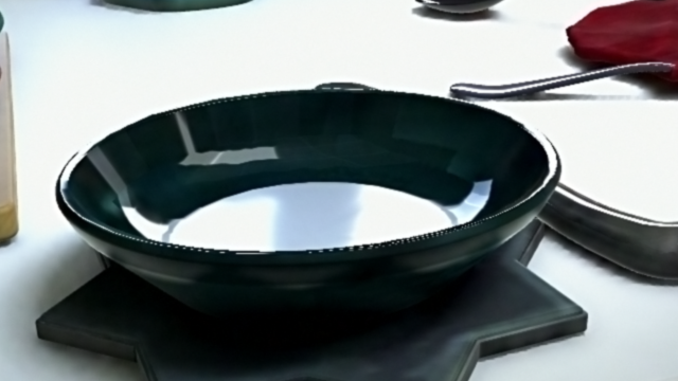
**Camera-wise, the dark mat at pixel (243, 374) or the dark green dish at pixel (406, 224), which is closer?**
The dark mat.

**Between the large spoon at pixel (488, 1) and the long serving utensil at pixel (672, 245), which is further from where the shot was taken?**
The large spoon.

**camera to the spot at pixel (580, 49) distance pls
(Unit: cm)**
46.2 cm.

**whats closer to the camera the spot at pixel (1, 44) or the spot at pixel (478, 350)**
The spot at pixel (478, 350).

**how far away is the long serving utensil at pixel (672, 245) from the spot at pixel (183, 274)
(Unit: cm)**
13.1 cm.

**Which would the camera see as farther away: the spot at pixel (183, 274) or the spot at pixel (361, 91)?**
The spot at pixel (361, 91).

